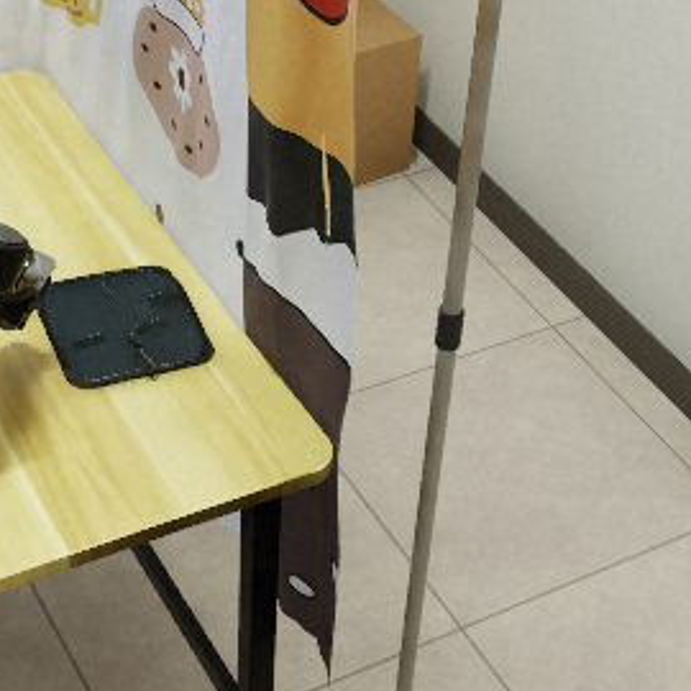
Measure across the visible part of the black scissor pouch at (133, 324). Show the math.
Actual span ≈ 19.1 cm
Opposite edges: (48, 339), (196, 314)
Apparent span = √((196 - 48)² + (339 - 314)²) = 150 px
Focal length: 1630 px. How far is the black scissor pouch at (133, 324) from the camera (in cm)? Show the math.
Depth = focal length × actual span / apparent span = 1630 × 19.1 / 150 = 207.6 cm
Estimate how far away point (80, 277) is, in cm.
217.5
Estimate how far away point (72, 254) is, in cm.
223.0
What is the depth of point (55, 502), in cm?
188.0
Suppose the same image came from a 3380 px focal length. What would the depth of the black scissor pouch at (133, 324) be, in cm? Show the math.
Depth = focal length × actual span / apparent span = 3380 × 19.1 / 150 = 430.4 cm
